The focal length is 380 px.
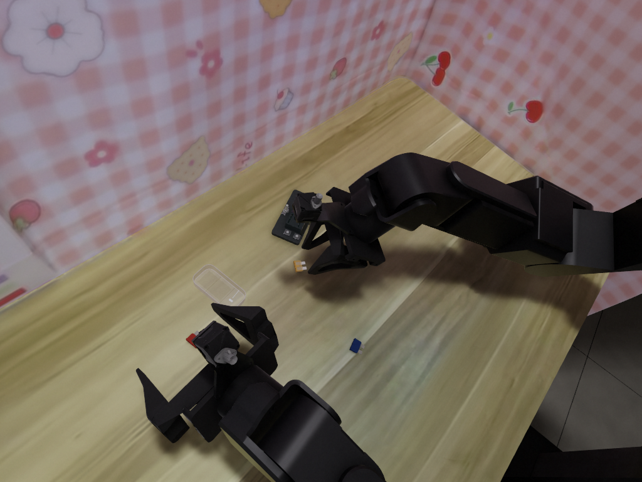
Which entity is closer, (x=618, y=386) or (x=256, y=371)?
(x=256, y=371)

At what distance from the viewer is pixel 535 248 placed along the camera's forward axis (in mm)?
508

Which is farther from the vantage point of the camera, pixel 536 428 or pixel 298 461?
pixel 536 428

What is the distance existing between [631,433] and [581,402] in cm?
19.4

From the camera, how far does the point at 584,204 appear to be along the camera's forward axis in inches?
22.00

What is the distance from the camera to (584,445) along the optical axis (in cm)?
131.1

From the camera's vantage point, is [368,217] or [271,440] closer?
[271,440]

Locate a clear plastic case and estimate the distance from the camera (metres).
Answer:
[229, 293], 0.549 metres

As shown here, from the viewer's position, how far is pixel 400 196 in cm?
41.9

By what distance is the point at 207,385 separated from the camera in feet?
1.18

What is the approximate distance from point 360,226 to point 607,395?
59.80 inches

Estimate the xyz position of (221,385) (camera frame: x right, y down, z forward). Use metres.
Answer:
(-0.091, 0.132, 0.351)

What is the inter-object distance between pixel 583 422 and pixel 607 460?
40.14 inches

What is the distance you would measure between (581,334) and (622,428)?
0.34 m

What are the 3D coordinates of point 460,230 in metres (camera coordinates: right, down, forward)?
(0.180, -0.013, 0.497)

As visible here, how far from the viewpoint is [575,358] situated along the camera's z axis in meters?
1.48

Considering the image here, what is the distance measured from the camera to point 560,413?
135.4 centimetres

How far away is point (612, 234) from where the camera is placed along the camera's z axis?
0.55 m
